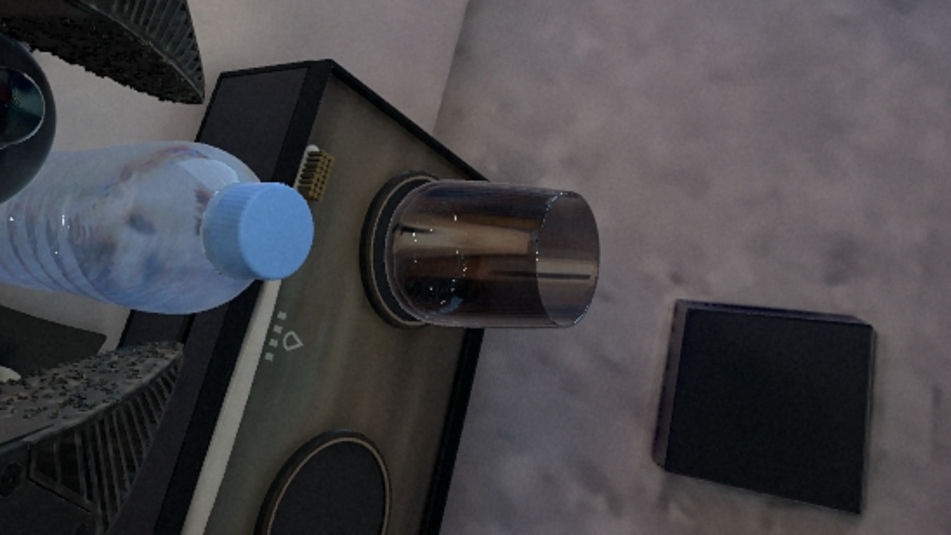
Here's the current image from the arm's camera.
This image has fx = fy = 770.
Operator: fingertips to the black square slab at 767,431, forward component along the approach axis only? No need to be exact.
Robot: Close to 8 in.
Operator: fingertips to the transparent glass, forward component along the approach axis only? No need to be exact.
Robot: Close to 7 in.
Operator: fingertips to the spot at 236,504, forward component along the approach axis only? No need to be exact.
Robot: Close to 6 in.
